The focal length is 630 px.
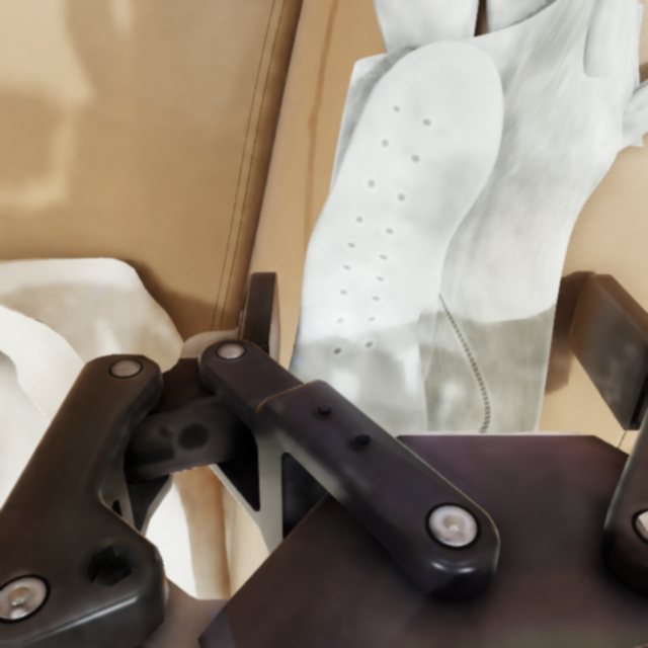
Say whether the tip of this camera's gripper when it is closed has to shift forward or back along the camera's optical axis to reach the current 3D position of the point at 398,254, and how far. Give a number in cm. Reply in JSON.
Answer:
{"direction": "back", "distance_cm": 3.6}

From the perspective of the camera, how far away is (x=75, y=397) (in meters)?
0.103

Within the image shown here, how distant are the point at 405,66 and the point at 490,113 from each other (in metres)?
0.019

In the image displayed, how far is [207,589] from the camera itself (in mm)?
278

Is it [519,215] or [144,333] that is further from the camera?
[144,333]

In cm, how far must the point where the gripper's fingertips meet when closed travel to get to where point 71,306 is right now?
23.9

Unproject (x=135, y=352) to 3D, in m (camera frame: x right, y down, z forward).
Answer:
(-0.105, 0.016, 0.349)

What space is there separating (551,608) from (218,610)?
0.040 metres

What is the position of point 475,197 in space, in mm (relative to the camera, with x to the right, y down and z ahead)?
(31, -26, 128)

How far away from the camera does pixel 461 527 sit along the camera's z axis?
0.073m

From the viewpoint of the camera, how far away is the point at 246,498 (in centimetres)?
11.4

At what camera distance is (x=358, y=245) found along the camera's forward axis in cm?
13.6

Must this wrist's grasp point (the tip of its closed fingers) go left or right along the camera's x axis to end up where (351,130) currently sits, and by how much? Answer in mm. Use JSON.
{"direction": "left", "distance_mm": 21}

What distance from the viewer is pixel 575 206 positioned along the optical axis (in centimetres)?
14.2

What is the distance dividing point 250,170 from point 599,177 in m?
0.266

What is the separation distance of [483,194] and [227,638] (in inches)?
4.22

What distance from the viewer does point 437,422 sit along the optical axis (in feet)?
0.554

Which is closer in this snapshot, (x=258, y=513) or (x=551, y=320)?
(x=258, y=513)

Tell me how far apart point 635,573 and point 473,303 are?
0.081 metres

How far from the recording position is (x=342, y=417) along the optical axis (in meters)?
0.092

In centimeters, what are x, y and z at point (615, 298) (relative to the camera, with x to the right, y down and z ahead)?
(6.8, -0.6, 14.5)

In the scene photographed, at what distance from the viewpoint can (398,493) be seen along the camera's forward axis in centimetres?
7.8

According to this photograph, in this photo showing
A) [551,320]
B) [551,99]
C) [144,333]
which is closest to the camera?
[551,99]

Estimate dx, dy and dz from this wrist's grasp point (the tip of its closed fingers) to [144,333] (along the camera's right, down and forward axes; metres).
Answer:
(-0.132, 0.014, 0.195)

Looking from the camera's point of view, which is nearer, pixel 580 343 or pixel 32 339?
pixel 580 343

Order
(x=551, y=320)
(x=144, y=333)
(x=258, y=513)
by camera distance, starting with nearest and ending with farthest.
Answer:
(x=258, y=513), (x=551, y=320), (x=144, y=333)
